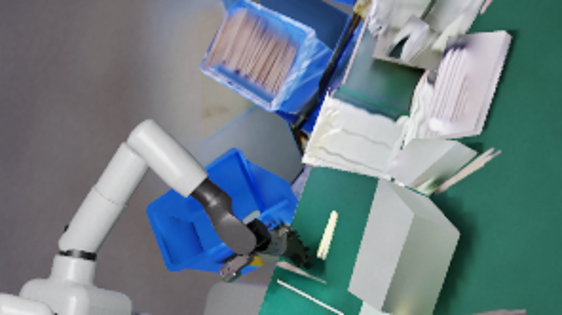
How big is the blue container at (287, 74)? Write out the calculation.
Physical span ≈ 35.1 cm
Edge pixels: (216, 33), (318, 84)
Span in the image = √((318 - 216)² + (84 - 33)²) = 114 px
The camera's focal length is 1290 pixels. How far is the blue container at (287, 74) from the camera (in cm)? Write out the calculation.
Depth = focal length × physical span / span in the image = 1290 × 35.1 / 114 = 397.2 cm
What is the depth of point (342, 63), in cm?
408.4
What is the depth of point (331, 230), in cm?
329.8
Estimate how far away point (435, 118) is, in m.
3.178
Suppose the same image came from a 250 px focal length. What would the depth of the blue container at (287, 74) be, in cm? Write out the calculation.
Depth = focal length × physical span / span in the image = 250 × 35.1 / 114 = 77.0 cm
